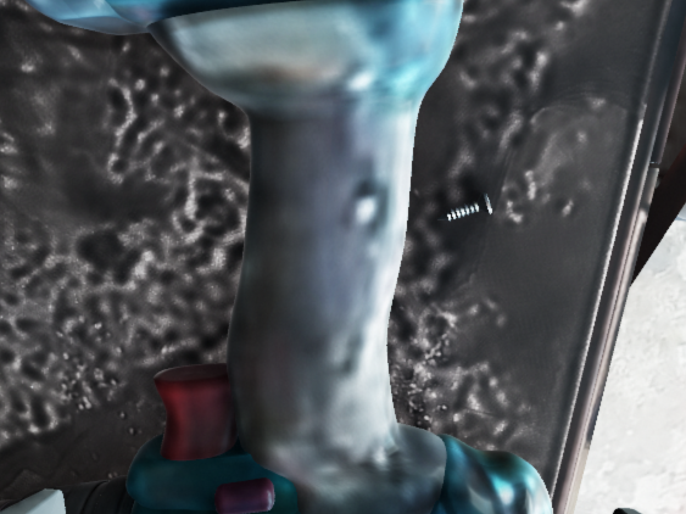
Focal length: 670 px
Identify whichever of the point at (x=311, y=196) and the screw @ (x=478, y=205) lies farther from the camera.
screw @ (x=478, y=205)
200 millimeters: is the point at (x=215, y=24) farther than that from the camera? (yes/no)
no
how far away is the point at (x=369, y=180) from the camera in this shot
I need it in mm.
154
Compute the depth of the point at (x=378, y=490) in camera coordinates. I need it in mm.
170
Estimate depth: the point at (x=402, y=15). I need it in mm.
135
